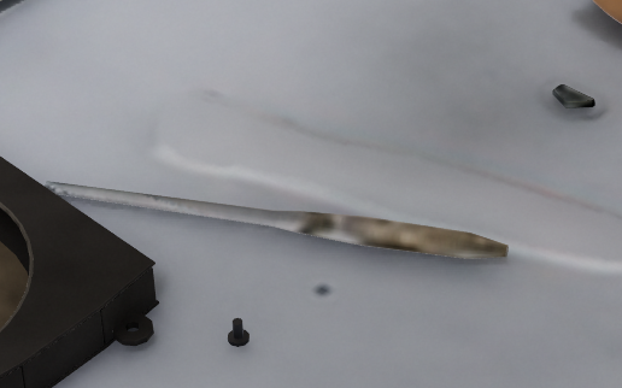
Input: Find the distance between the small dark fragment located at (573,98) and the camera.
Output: Roughly 561 millimetres.
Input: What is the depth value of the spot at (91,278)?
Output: Roughly 511 millimetres.
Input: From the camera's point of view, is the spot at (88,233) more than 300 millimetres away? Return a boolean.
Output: True
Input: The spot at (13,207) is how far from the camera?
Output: Roughly 528 millimetres.
